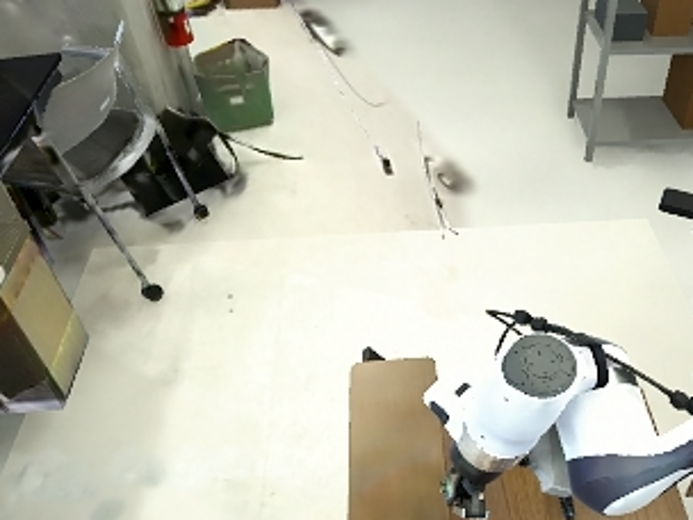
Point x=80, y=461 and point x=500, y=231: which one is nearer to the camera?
point x=80, y=461
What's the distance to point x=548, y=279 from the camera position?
8 ft
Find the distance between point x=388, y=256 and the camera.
9 ft
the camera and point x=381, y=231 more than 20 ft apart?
no
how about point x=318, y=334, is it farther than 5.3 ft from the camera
yes
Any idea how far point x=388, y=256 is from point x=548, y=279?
2 ft
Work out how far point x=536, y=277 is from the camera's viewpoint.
8 ft
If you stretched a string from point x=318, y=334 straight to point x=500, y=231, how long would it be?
3 ft
